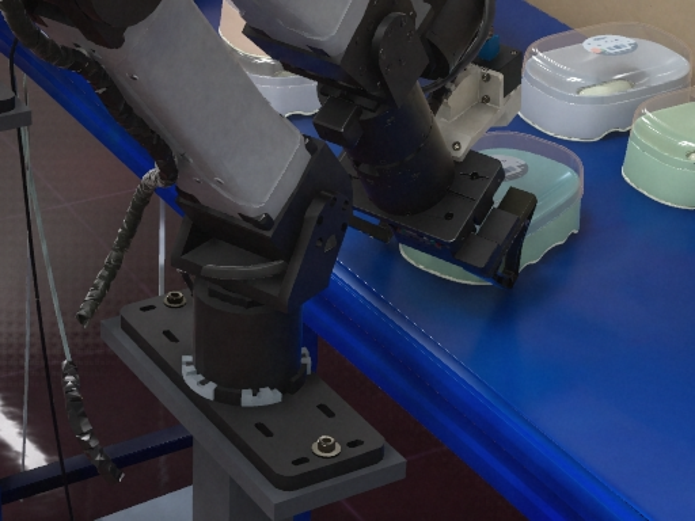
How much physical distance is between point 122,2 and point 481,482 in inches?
64.06

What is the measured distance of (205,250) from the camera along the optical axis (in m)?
1.11

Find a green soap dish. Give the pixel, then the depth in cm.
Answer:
(530, 250), 129.6 cm

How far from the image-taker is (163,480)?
239.4cm

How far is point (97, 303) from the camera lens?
117.2cm

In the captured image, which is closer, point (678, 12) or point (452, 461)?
point (678, 12)

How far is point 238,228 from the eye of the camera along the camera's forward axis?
3.492ft

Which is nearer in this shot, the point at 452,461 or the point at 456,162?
the point at 456,162

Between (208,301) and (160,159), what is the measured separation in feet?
0.41

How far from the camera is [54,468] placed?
6.932 feet

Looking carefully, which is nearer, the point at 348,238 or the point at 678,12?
the point at 348,238

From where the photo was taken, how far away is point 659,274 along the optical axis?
4.298ft

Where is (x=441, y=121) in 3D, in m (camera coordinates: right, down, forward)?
(0.059, -0.087, 1.239)

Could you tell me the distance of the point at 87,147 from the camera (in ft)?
10.38

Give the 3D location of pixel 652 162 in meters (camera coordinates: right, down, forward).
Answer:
(0.215, -0.069, 1.397)

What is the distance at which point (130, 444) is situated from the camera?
215.8 centimetres

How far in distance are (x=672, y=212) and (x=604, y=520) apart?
36.3cm

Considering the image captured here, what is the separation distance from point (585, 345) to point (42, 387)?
1.44 metres
